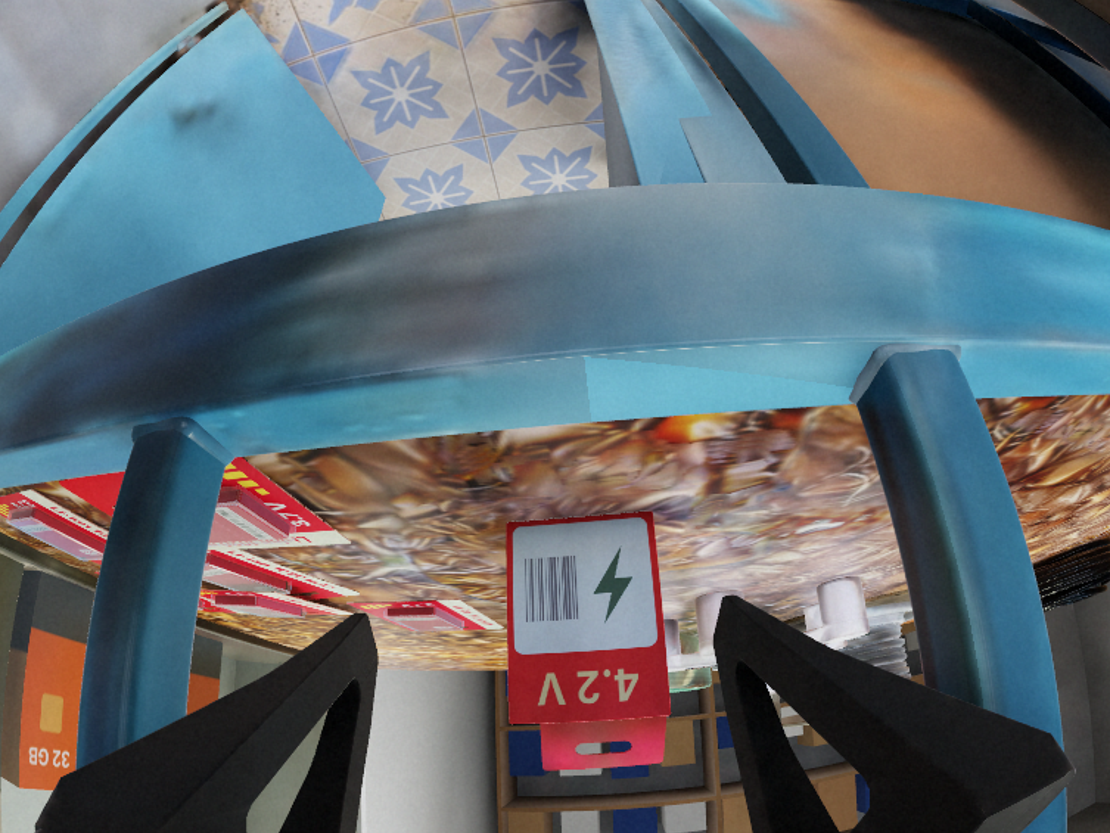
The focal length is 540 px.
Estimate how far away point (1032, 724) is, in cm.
6.2
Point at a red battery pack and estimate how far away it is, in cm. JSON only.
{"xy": [224, 599], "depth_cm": 28.0}
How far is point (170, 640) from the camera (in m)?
0.105
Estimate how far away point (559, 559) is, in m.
0.195
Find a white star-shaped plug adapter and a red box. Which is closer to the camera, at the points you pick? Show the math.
White star-shaped plug adapter: pixel (827, 628), depth ~ 32.7 cm
Red box: pixel (619, 683), depth ~ 17.3 cm
Comparison: 17.3 < 32.7
Closer: red box
